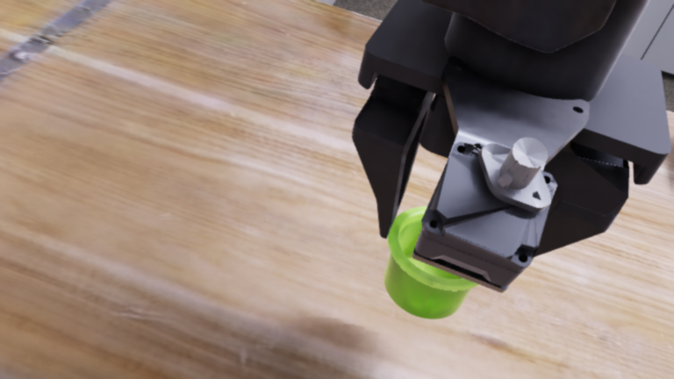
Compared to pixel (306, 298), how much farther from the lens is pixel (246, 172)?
2.7 inches
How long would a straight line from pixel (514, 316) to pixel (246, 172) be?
7.8 inches
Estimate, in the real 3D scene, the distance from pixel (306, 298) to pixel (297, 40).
11.5 inches
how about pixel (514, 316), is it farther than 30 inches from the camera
nope
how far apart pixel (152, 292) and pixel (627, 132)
9.8 inches
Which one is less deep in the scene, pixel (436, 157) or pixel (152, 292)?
pixel (152, 292)
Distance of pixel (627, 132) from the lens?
7.6 inches
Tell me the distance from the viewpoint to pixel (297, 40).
22.2 inches
